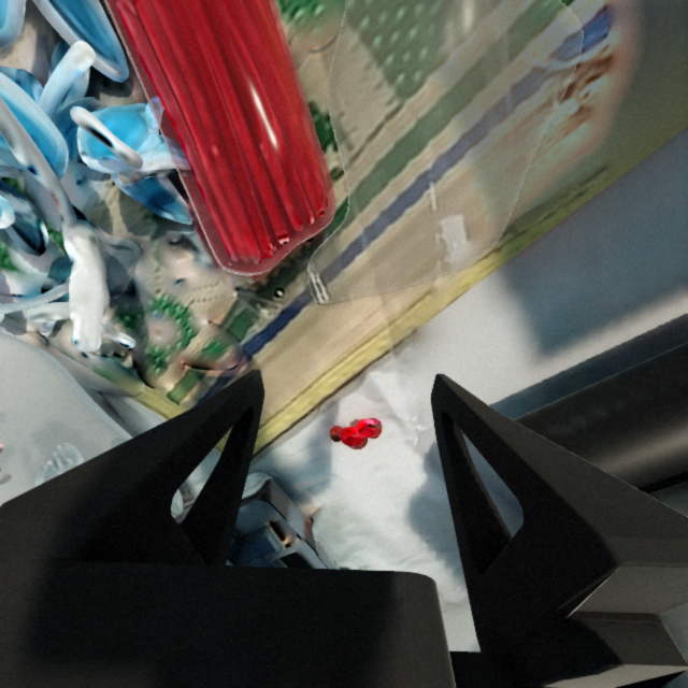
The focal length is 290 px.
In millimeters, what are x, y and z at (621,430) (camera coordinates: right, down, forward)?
(156, 49, 164)

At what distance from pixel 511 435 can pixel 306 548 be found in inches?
14.12

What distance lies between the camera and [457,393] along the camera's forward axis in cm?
9.5

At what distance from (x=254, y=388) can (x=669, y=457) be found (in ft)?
0.694

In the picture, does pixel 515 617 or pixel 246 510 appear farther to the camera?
pixel 246 510

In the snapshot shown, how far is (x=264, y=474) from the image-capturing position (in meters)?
0.300

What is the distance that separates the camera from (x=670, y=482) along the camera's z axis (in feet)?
0.508

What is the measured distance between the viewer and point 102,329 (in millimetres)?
159

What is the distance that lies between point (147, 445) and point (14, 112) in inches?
7.05

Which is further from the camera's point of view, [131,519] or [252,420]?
[252,420]

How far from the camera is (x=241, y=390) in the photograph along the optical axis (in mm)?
97

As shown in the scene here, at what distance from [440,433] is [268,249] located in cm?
13.2

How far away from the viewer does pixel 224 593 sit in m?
0.039

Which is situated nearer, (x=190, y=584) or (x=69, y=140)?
(x=190, y=584)

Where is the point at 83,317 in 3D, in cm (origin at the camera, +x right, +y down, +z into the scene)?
(-13.4, -1.4, 15.1)

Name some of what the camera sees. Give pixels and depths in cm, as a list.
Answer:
- clear plastic sleeve (495,81): 15.2 cm
- artificial flower (95,286): 15.3 cm
- small red flower (353,439): 25.6 cm

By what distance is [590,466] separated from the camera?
0.198 ft

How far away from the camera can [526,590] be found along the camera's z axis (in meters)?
0.061
